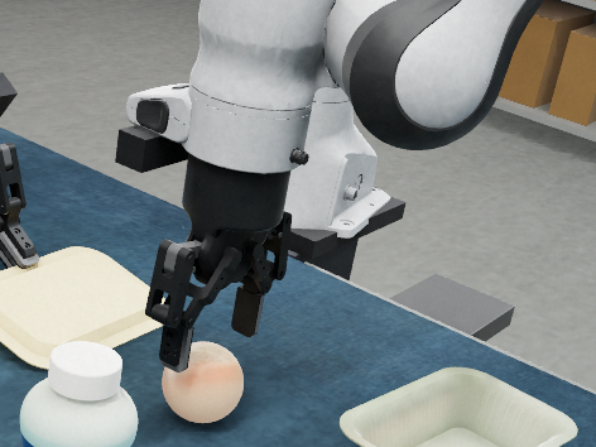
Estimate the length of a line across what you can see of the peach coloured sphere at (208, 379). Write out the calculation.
Physical span ≈ 6.2 cm
Edge pixels: (174, 410), (235, 357)
Span in pixels = √((235 − 174)² + (410 − 357)²) = 81 px
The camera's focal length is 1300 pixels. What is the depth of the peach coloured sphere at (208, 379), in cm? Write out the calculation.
Distance = focal length × physical span / span in pixels = 1300 × 6.2 / 81 = 99.5 cm
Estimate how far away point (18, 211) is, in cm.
115.0
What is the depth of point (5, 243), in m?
1.148
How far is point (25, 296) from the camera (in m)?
1.106
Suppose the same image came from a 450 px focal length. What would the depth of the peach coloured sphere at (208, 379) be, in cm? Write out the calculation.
Distance = focal length × physical span / span in pixels = 450 × 6.2 / 81 = 34.4 cm
